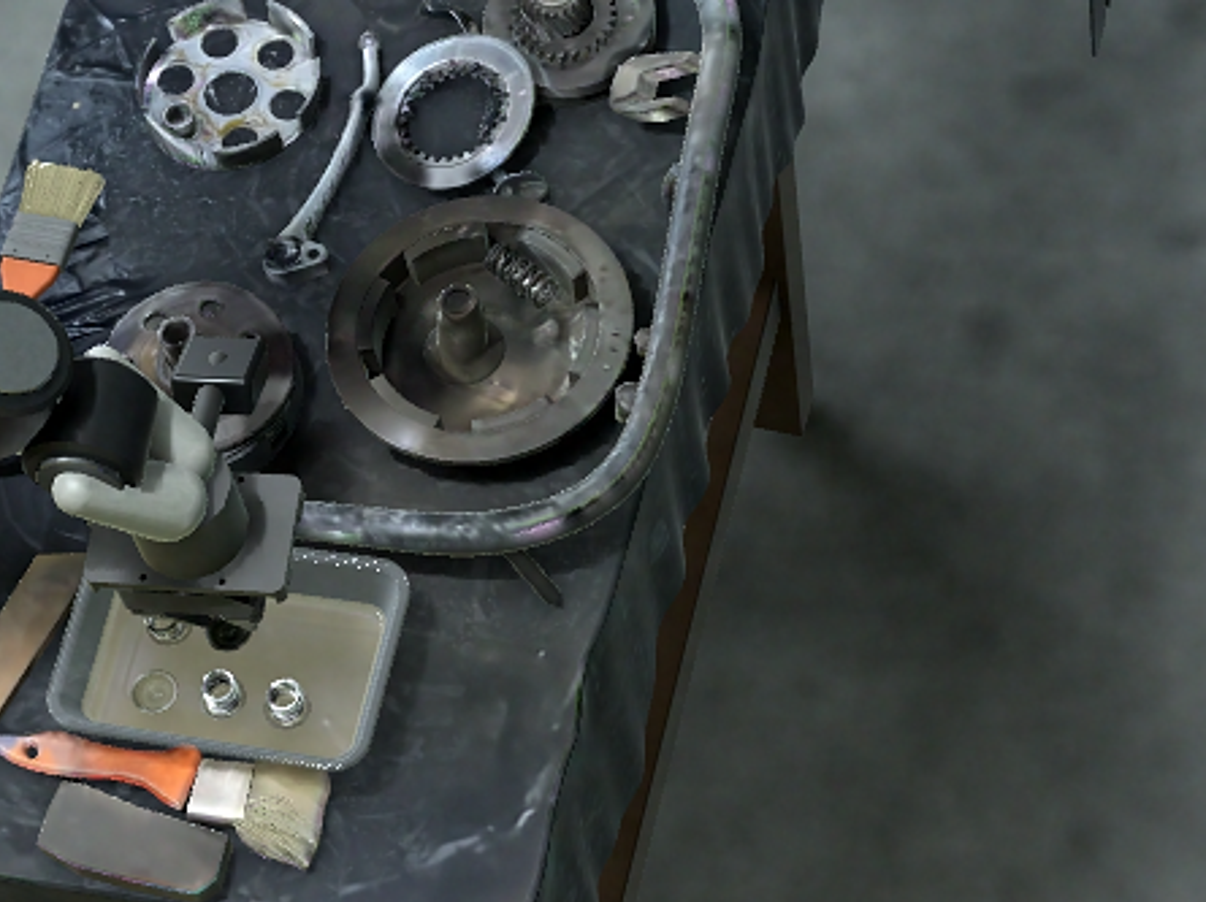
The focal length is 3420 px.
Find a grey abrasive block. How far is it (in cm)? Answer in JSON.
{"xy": [199, 860], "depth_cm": 172.8}
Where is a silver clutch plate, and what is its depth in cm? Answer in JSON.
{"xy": [299, 79], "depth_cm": 196.4}
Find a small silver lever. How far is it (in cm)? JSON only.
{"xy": [307, 258], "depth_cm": 189.3}
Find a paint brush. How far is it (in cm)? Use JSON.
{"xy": [242, 800], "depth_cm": 174.7}
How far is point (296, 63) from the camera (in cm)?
197.0
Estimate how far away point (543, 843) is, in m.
1.728
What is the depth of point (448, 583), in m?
1.803
